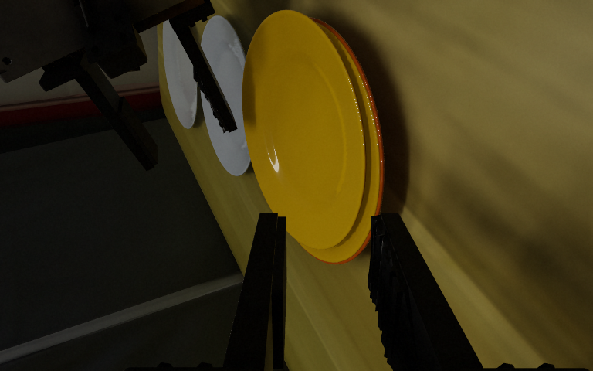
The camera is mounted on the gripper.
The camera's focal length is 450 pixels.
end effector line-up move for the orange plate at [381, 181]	0.029 m to the right, 0.004 m up.
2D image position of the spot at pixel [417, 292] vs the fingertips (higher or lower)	Lower.
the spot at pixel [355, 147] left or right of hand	Right.
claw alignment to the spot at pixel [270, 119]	0.030 m to the left, 0.007 m up.
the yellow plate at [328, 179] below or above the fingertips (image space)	Above.
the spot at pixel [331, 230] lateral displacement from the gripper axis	0.009 m to the right.
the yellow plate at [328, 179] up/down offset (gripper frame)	0.015 m down.
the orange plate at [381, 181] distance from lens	0.217 m.
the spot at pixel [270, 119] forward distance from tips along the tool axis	0.168 m.
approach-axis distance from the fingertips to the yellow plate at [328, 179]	0.107 m.
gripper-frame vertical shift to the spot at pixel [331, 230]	0.041 m down.
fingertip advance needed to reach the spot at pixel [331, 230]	0.092 m.
